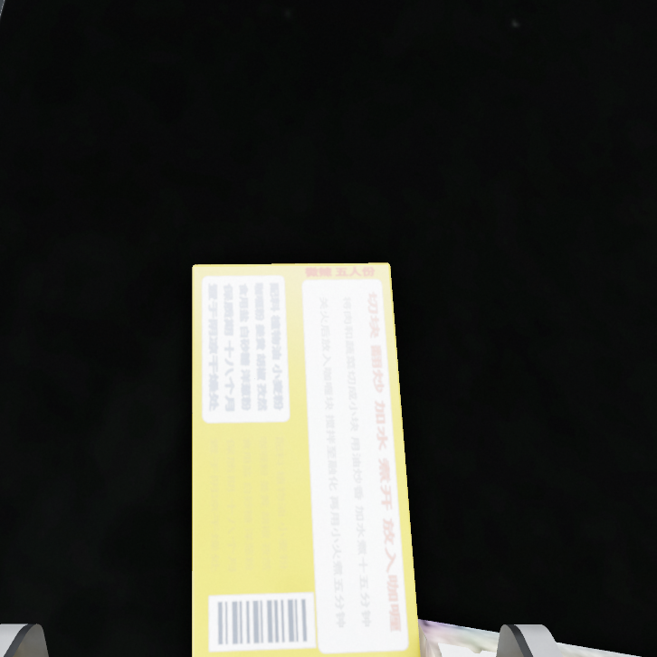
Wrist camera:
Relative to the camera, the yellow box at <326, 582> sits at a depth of 0.168 meters.
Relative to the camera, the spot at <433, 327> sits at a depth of 0.196 meters.
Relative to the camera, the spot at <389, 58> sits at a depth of 0.207 meters.
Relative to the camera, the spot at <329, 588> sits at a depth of 0.168 meters.
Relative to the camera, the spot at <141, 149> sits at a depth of 0.196 meters.
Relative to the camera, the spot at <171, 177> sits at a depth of 0.195 meters.
